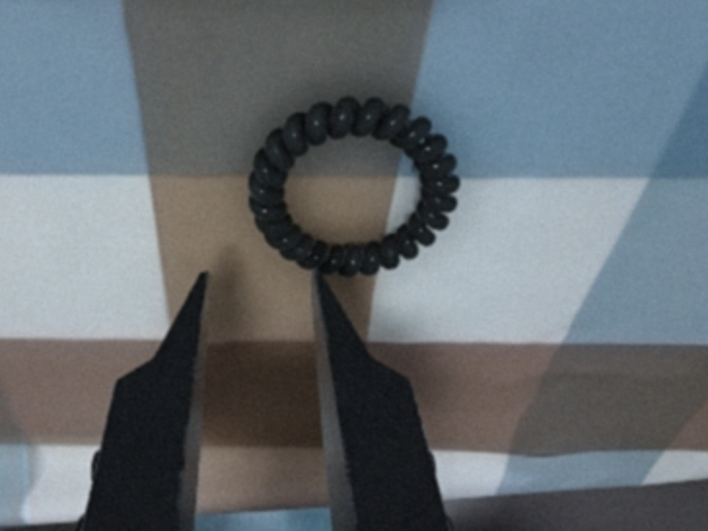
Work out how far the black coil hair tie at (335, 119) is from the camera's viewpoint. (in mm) about 121 millimetres
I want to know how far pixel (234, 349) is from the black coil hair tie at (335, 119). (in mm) about 94 millimetres
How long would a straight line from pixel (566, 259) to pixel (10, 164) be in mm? about 156 millimetres
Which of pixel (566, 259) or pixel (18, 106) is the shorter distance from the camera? pixel (18, 106)
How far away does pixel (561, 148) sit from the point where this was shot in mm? about 147 millimetres
